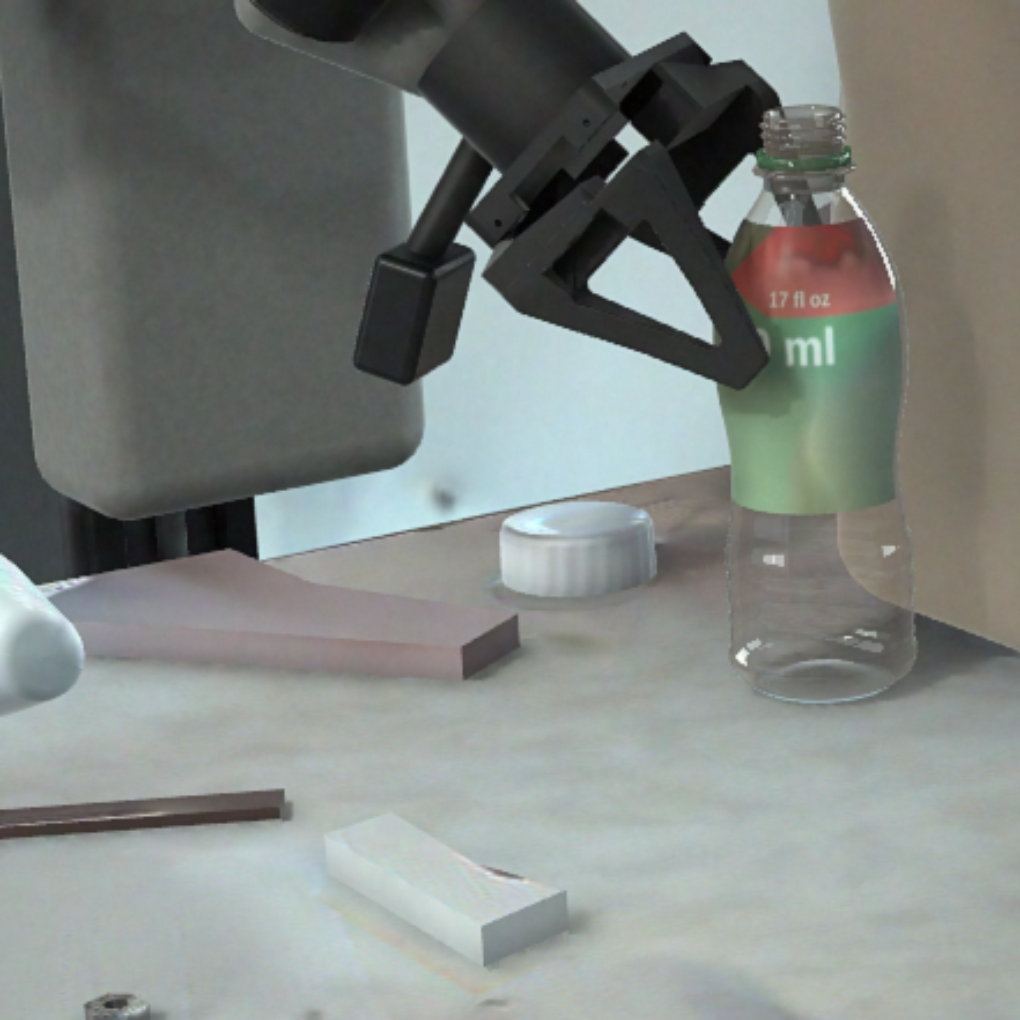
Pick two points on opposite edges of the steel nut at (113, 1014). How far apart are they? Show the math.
Physical span ≈ 1.7 cm
Edge pixels: (85, 1014), (149, 1014)
Apparent span = 149 - 85 = 64 px
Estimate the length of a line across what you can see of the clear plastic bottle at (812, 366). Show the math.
Physical span ≈ 19.2 cm
Edge pixels: (807, 104), (820, 702)
Apparent span = √((820 - 807)² + (702 - 104)²) = 598 px
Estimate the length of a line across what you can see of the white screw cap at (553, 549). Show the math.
Physical span ≈ 5.5 cm
Edge pixels: (500, 549), (653, 549)
Apparent span = 653 - 500 = 153 px
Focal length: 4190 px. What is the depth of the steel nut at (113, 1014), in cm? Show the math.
Depth = focal length · physical span / apparent span = 4190 · 1.7 / 64 = 111.3 cm
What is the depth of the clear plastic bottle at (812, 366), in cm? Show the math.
Depth = focal length · physical span / apparent span = 4190 · 19.2 / 598 = 134.5 cm
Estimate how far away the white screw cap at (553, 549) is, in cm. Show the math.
Depth = focal length · physical span / apparent span = 4190 · 5.5 / 153 = 150.6 cm
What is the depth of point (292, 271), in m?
1.861
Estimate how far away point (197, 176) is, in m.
1.829
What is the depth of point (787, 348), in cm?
132.1
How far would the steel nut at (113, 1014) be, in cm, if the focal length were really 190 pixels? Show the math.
Depth = focal length · physical span / apparent span = 190 · 1.7 / 64 = 5.0 cm
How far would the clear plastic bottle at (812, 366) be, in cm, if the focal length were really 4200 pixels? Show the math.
Depth = focal length · physical span / apparent span = 4200 · 19.2 / 598 = 134.8 cm
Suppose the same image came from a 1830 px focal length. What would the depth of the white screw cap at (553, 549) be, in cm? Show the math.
Depth = focal length · physical span / apparent span = 1830 · 5.5 / 153 = 65.8 cm
